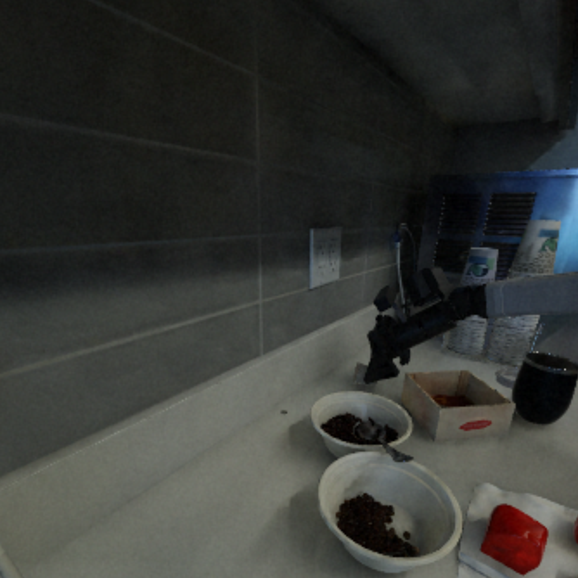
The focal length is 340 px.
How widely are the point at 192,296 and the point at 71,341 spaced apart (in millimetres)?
156

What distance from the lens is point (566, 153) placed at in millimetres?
1164

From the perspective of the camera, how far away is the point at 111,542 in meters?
0.329

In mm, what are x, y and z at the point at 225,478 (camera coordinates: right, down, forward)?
(-88, 273, 425)

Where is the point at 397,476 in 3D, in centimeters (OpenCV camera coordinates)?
(13.8, 24.5, 38.2)

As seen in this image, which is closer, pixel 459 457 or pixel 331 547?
pixel 331 547

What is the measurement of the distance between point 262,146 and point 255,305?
0.774 ft

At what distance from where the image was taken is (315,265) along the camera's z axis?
0.683 metres

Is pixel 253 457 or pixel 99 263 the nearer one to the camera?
pixel 99 263

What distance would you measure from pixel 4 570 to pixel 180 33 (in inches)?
20.11

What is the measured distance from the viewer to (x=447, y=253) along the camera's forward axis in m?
0.956

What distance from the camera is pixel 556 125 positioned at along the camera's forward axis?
3.865ft

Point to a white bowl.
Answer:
(371,473)

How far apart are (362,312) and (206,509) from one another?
0.620 m

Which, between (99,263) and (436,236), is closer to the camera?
(99,263)

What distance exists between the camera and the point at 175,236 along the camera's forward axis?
0.438 meters

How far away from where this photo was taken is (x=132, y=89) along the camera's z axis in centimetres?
38.9

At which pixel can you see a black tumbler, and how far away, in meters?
(552, 378), 0.523 meters

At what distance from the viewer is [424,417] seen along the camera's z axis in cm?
53.5
